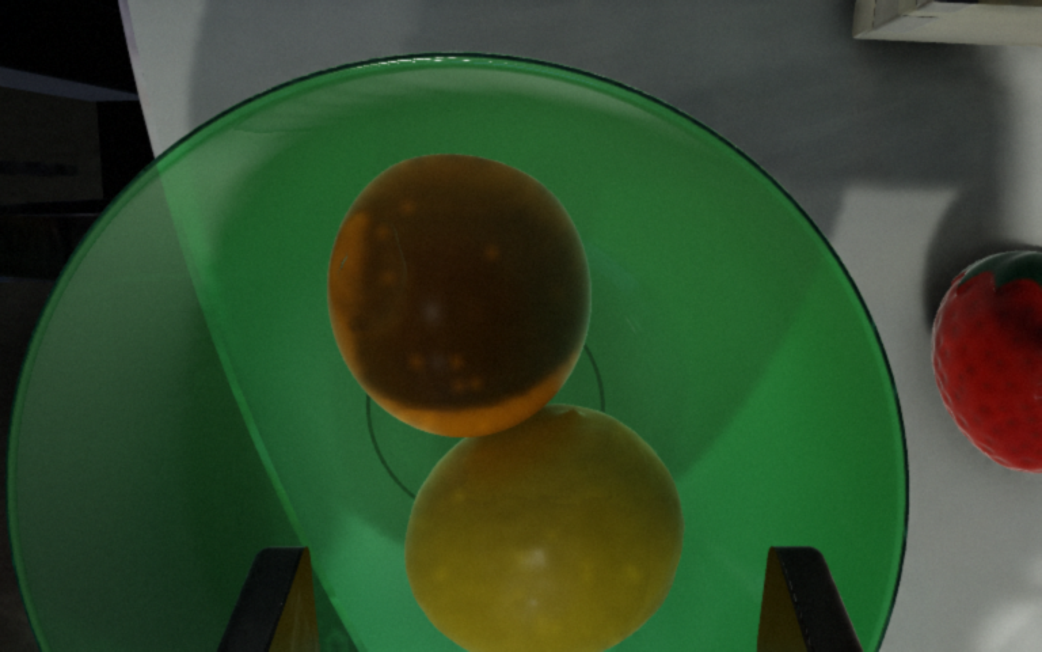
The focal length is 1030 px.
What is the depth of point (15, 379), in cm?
103.5
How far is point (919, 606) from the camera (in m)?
0.258
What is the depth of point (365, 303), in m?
0.199
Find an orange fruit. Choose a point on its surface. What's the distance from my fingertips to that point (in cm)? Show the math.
Where the fingertips would meet: at (538, 578), depth ≈ 14.9 cm
Orange fruit: at (437, 232), depth ≈ 19.1 cm
Forward = object depth - fingertip depth = 19.1 - 14.9 = 4.2 cm
Right of the fingertips ≈ -1.8 cm
Down from the fingertips ≈ -5.4 cm
Total distance = sqrt(forward^2 + right^2 + down^2) = sqrt(4.2^2 + (-1.8)^2 + (-5.4)^2) = 7.1 cm
